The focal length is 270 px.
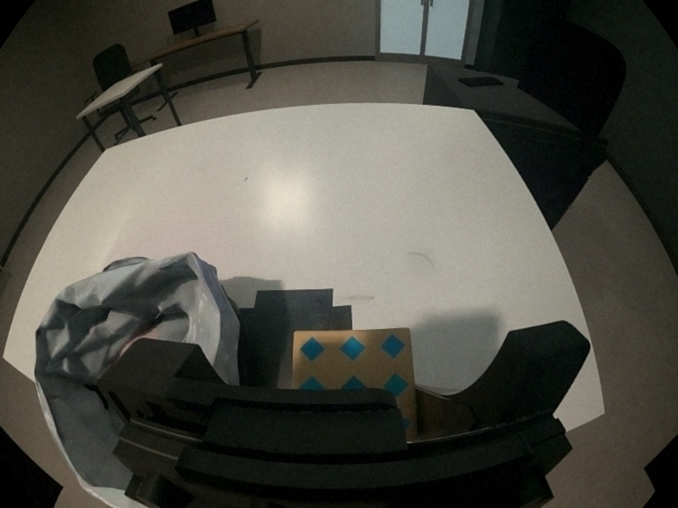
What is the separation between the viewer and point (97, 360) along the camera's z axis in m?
0.259

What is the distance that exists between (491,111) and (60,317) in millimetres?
1186

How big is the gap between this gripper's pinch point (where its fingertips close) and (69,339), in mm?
362

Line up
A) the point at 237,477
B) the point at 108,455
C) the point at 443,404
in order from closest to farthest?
the point at 237,477 → the point at 443,404 → the point at 108,455

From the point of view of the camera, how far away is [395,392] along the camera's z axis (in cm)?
11.3

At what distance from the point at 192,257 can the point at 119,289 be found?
8.3 cm

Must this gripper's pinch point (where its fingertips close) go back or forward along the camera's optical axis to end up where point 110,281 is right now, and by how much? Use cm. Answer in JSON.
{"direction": "forward", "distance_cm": 5.2}

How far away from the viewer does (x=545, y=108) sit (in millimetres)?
832

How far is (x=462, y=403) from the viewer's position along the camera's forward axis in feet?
0.225

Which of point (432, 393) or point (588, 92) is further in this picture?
point (588, 92)

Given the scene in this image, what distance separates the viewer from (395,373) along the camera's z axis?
0.387ft

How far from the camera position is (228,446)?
29mm

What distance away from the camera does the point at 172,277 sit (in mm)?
244

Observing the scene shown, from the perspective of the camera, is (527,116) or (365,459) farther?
(527,116)

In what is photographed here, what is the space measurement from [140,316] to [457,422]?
14.82 inches

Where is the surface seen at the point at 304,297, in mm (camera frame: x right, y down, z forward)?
(-45, 56, 348)

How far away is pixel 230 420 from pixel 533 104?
53.14 inches

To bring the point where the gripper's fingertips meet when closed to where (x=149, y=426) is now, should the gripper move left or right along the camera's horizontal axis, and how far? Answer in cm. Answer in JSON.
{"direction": "left", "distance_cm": 4.3}

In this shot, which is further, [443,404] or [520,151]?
[520,151]

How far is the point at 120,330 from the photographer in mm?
271

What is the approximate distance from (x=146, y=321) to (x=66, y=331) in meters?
0.123

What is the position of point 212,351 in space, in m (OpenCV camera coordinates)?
(-0.110, 0.085, 0.209)

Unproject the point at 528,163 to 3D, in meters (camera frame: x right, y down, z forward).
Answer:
(0.792, -0.379, 0.907)

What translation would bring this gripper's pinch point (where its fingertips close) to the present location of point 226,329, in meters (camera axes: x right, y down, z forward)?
(-0.107, -0.013, 0.076)

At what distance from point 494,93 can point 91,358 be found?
141.3 cm

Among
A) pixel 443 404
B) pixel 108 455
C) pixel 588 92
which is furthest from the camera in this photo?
pixel 588 92

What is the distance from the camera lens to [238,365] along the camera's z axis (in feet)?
0.815
